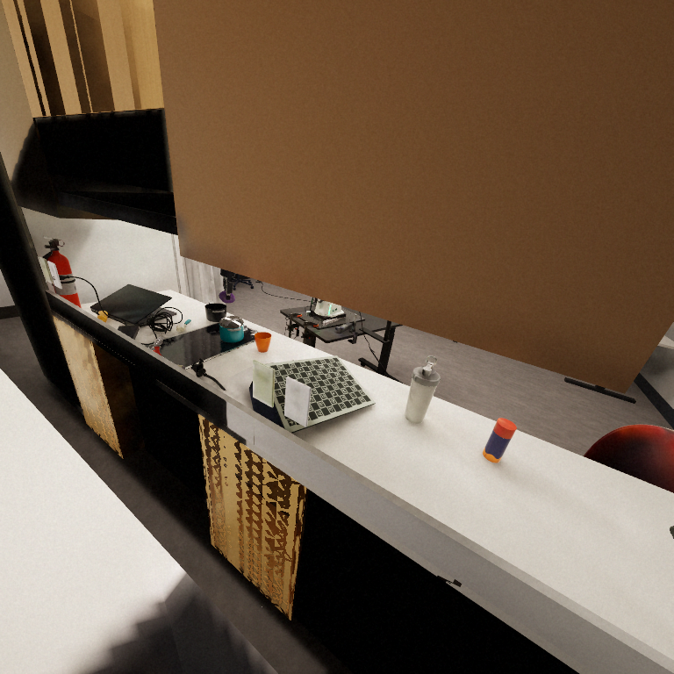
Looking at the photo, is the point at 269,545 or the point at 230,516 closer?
the point at 269,545

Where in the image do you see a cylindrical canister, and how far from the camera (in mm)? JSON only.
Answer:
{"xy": [502, 434], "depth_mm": 817}

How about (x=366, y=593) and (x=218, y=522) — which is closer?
(x=366, y=593)

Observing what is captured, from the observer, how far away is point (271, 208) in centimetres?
52.5

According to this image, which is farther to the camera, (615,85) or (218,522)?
(218,522)

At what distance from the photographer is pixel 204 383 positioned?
87.4 centimetres

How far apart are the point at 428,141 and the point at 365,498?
683 millimetres

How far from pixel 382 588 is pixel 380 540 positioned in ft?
0.56

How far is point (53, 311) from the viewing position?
1417 mm

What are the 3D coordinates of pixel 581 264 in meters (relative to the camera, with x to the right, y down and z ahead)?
(0.286, -0.085, 0.323)

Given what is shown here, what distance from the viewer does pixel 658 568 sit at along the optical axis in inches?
24.88

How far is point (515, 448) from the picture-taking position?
3.044 ft

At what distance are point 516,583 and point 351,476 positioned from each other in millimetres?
342

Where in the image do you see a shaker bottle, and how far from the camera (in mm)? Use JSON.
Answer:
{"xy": [427, 383], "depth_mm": 892}

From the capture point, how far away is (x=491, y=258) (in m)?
0.37

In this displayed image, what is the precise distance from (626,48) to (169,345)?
1.46 meters

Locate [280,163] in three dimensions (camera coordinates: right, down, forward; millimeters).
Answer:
(-100, -306, 487)

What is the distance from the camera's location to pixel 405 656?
0.75 m

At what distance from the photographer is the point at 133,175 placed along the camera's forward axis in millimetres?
725
